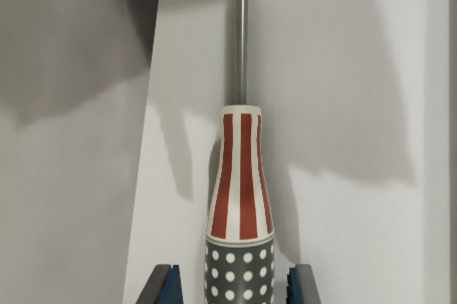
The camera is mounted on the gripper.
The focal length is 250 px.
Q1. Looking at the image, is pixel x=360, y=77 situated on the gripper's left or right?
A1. Right.

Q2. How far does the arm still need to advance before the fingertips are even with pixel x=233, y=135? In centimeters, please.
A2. 2.1 cm.

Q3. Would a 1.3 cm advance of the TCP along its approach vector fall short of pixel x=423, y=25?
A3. Yes.

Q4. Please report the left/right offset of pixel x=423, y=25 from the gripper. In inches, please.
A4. Right: 2.9 in.

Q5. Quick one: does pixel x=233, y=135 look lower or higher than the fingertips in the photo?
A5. Higher.

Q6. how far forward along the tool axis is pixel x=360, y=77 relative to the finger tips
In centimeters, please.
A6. 3.2 cm.

